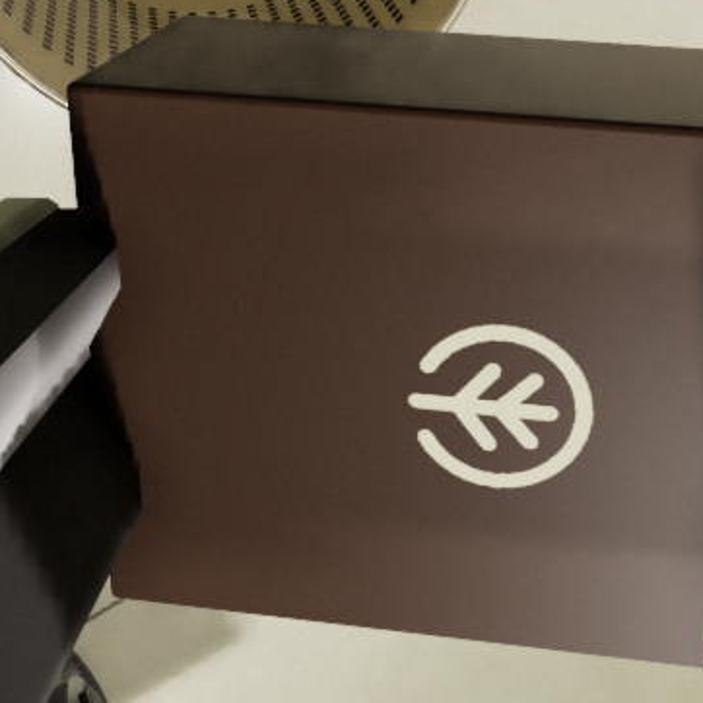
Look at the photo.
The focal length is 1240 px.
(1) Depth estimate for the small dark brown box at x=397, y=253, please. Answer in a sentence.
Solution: The camera is separated from the small dark brown box at x=397, y=253 by 0.083 meters.
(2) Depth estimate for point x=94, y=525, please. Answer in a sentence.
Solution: The camera is separated from point x=94, y=525 by 0.085 meters.
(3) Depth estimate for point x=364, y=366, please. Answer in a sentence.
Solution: The camera is separated from point x=364, y=366 by 0.087 meters.
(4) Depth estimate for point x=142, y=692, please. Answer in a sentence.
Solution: The camera is separated from point x=142, y=692 by 1.027 meters.
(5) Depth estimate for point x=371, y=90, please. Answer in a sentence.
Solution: The camera is separated from point x=371, y=90 by 0.083 meters.
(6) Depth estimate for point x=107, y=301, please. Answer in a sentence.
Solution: The camera is separated from point x=107, y=301 by 0.085 meters.
